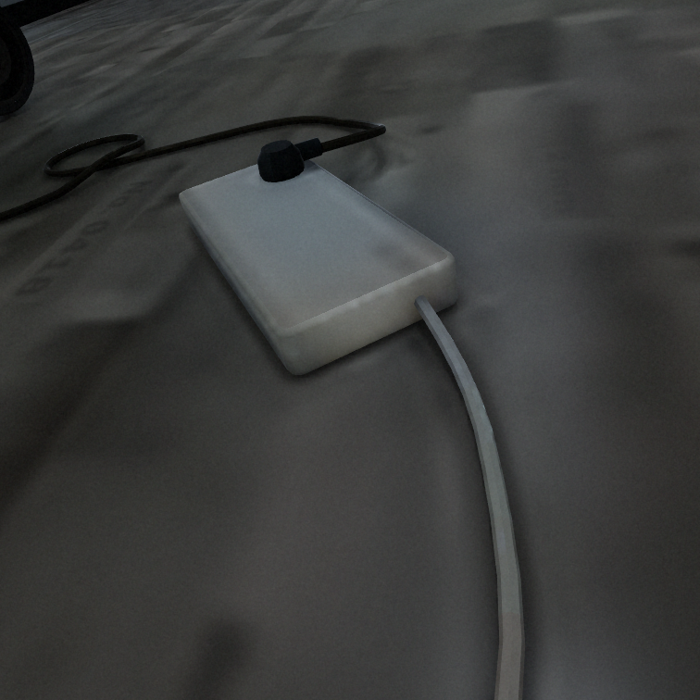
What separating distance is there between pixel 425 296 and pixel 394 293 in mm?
21

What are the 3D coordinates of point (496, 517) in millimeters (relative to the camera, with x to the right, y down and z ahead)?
(54, 61, 208)

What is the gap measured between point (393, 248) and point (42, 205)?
1.403ft

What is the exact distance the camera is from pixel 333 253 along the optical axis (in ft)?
1.09

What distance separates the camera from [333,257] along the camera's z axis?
32.9 cm

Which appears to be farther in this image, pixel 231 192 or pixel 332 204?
pixel 231 192

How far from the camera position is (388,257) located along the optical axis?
0.32 meters

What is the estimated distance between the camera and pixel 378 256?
1.053ft

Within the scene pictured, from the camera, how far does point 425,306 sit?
300 mm

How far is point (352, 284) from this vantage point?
0.995 feet

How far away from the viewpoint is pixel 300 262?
33.2 cm

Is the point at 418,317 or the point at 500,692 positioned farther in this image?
the point at 418,317

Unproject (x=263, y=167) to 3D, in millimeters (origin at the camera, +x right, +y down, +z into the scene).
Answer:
(-65, -138, 428)

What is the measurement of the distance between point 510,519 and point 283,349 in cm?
13.8

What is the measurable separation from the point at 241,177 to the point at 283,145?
0.155 feet

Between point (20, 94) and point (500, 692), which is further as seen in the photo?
point (20, 94)

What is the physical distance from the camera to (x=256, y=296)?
0.31 meters
